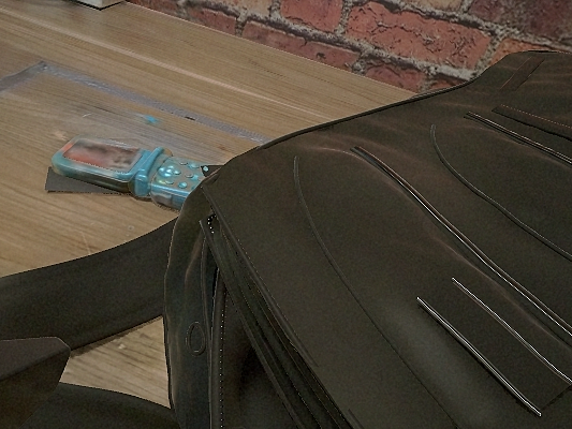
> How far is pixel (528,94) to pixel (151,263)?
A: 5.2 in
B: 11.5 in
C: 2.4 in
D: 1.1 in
B
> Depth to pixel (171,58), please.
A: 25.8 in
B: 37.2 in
A
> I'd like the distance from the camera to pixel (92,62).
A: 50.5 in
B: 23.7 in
B
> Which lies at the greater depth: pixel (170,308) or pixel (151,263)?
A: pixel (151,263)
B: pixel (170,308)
A
